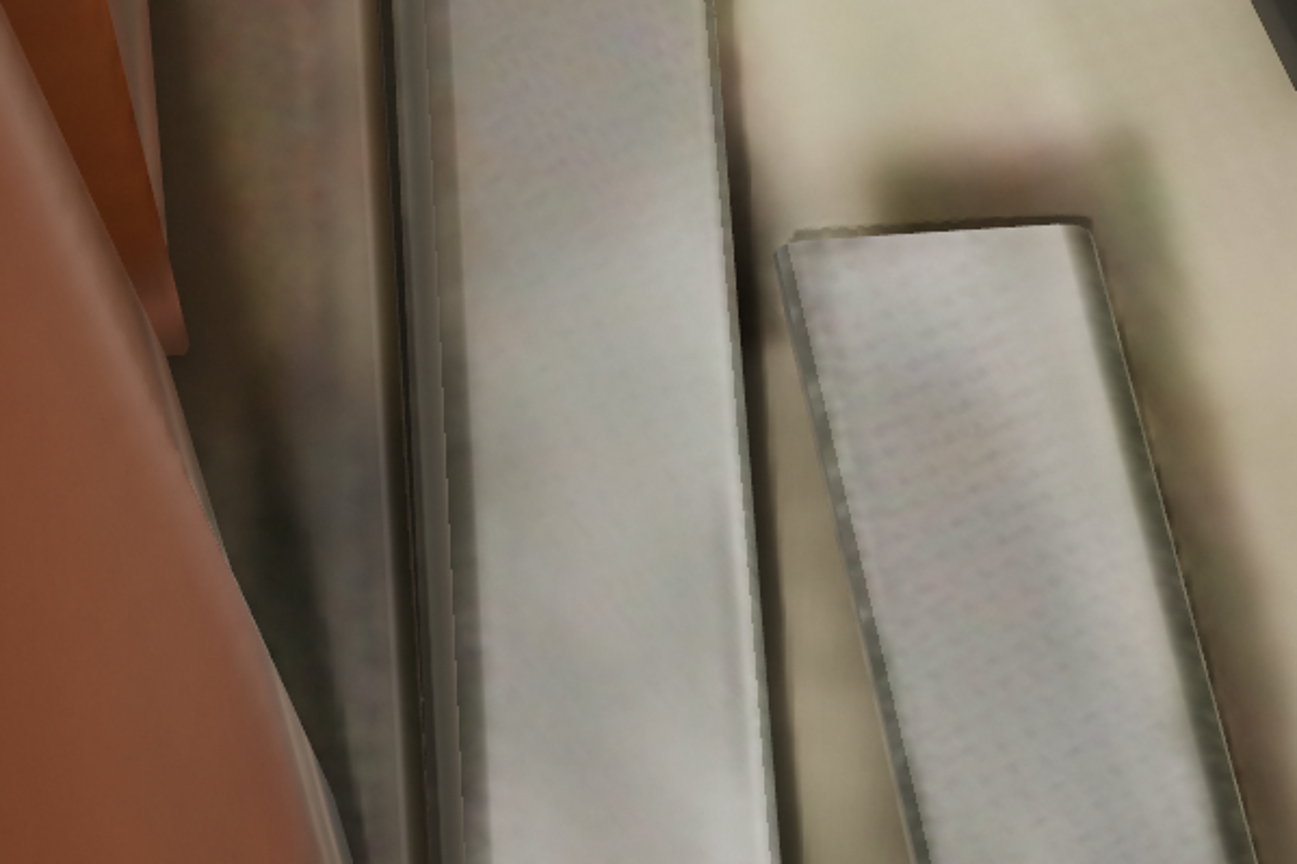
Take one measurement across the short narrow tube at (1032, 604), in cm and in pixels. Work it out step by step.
True size ~ 2.9 cm
Endpoints: (859, 645), (1179, 571)
Size in the image = sqrt((1179 - 859)**2 + (645 - 571)**2) = 328 px
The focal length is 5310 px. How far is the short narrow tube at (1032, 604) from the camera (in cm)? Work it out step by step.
Distance from the camera = focal length * true size / size in the image = 5310 * 2.9 / 328 = 46.9 cm
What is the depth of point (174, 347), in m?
0.47
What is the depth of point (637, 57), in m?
0.48
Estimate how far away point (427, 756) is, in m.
0.47
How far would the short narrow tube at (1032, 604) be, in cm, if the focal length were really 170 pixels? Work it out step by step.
Distance from the camera = focal length * true size / size in the image = 170 * 2.9 / 328 = 1.5 cm
